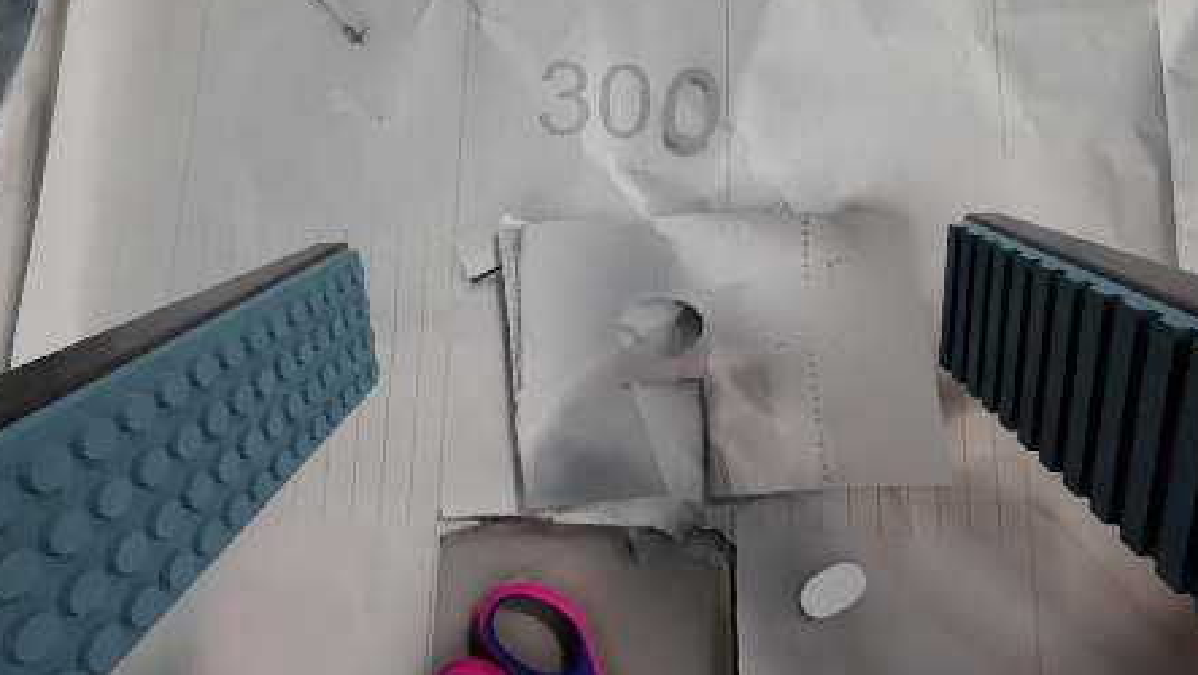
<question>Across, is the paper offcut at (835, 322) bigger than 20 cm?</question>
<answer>No.</answer>
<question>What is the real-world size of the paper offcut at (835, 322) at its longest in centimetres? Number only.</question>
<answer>14.5</answer>
